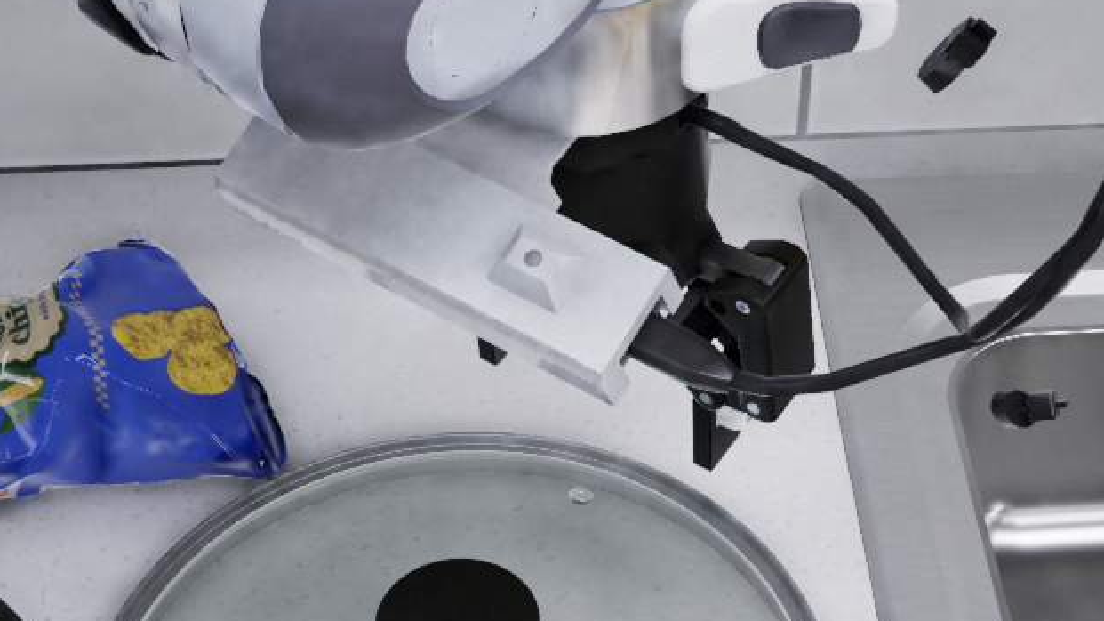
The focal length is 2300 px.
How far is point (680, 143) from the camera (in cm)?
67.3
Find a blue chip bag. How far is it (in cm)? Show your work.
Position in the image: (121, 338)
Edges: (76, 258), (96, 483)
Apparent span = sqrt((96 - 76)**2 + (483 - 258)**2) = 226 px
Physical span ~ 9.5 cm
Depth = focal length * physical span / apparent span = 2300 * 9.5 / 226 = 96.7 cm
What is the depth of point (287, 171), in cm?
63.6
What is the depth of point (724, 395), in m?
0.75
